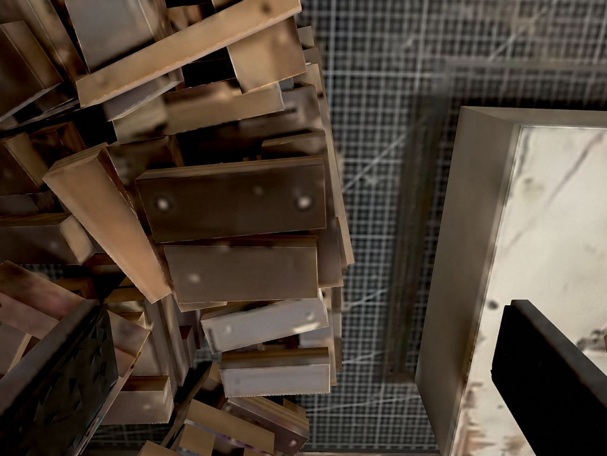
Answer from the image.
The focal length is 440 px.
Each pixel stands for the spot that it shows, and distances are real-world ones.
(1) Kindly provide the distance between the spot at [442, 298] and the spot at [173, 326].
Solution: approx. 16.0 cm
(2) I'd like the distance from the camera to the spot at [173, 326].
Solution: approx. 24.4 cm
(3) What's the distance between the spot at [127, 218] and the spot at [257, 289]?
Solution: approx. 6.3 cm
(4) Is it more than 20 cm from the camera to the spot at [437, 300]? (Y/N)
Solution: Y
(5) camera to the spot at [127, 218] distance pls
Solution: approx. 17.9 cm
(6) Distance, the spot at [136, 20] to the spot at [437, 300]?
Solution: approx. 22.7 cm
